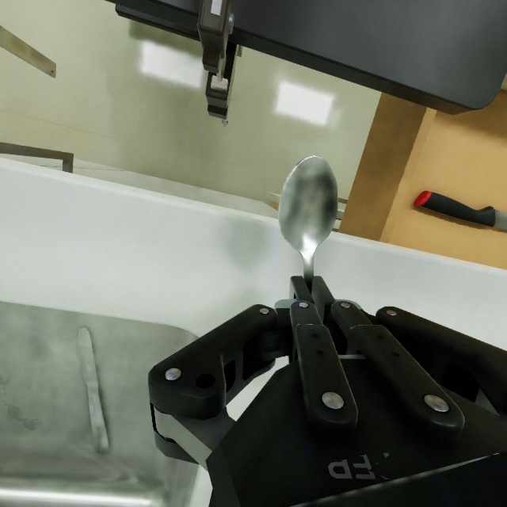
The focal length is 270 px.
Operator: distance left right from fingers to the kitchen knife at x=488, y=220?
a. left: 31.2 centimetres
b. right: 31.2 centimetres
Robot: b
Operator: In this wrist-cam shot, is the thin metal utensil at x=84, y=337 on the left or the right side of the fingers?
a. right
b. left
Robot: b
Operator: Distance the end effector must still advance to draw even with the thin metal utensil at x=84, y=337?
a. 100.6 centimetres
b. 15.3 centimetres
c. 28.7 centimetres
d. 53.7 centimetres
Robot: b
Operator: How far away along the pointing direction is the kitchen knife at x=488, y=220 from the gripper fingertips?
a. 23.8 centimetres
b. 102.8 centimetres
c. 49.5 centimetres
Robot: a
